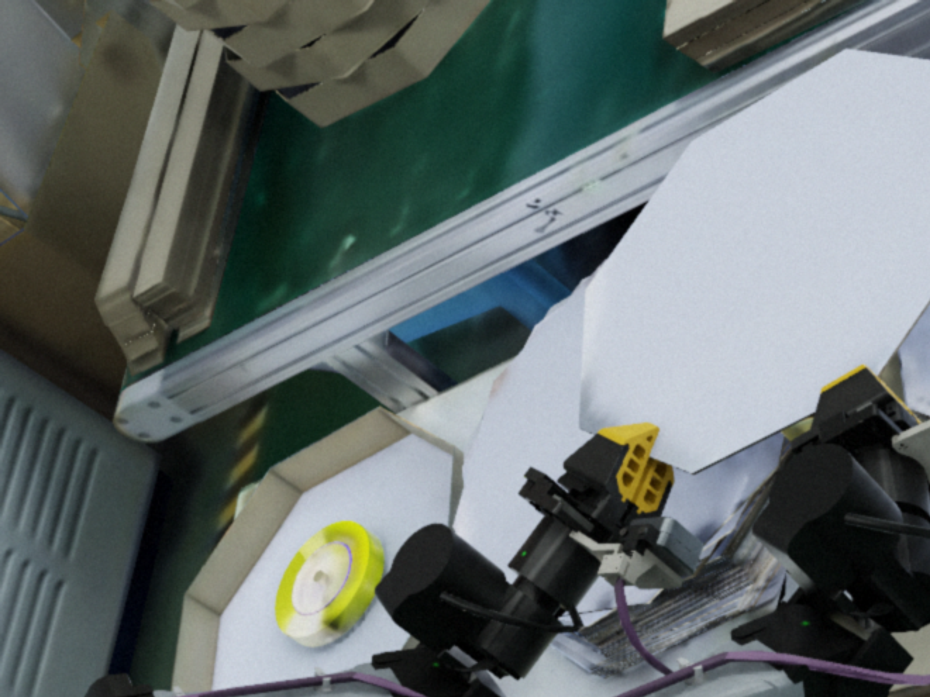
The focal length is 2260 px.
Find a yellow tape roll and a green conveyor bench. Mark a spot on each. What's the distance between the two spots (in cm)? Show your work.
Yellow tape roll: at (330, 607), depth ≈ 209.5 cm
Green conveyor bench: at (555, 103), depth ≈ 203.8 cm
Difference in the image plane ≈ 50.5 cm
Depth difference = 209.5 − 203.8 = 5.7 cm
Straight-line distance = √(difference in the image plane² + depth difference²) = √(50.5² + 5.7²) = 50.8 cm
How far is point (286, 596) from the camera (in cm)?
215.3
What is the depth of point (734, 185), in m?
1.727
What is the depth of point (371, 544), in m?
2.111
